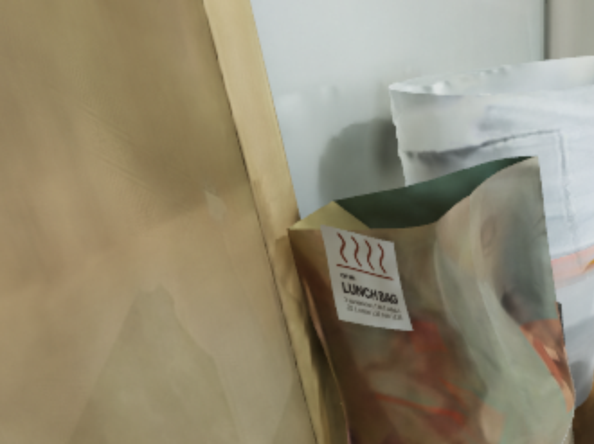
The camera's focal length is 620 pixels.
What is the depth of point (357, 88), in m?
0.692
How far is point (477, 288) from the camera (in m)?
0.438
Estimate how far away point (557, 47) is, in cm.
112.8
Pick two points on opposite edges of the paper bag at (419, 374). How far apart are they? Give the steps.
Physical span ~ 18.4 cm
Edges: (340, 395), (565, 338)
Apparent span = sqrt((565 - 340)**2 + (395 - 338)**2) = 232 px
